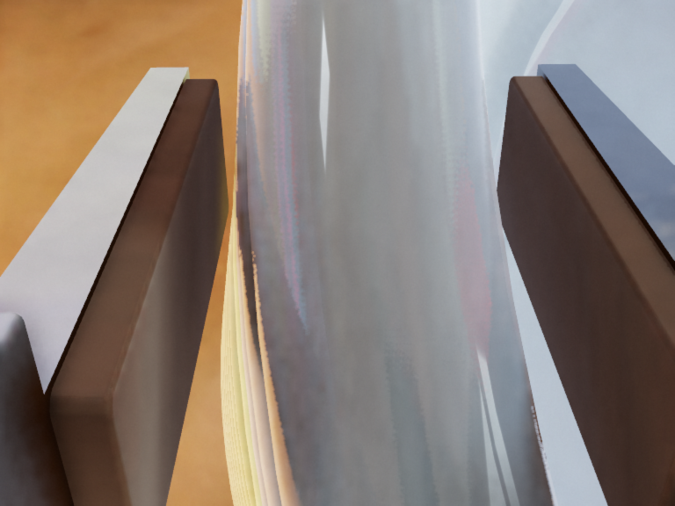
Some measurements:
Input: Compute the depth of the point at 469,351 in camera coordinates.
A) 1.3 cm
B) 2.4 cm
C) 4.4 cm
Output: C
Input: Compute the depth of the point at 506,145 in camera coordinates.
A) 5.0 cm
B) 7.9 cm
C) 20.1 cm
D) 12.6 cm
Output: B
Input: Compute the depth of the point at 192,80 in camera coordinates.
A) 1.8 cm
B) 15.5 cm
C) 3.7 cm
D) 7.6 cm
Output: D
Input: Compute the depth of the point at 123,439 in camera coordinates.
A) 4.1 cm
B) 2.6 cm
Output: A
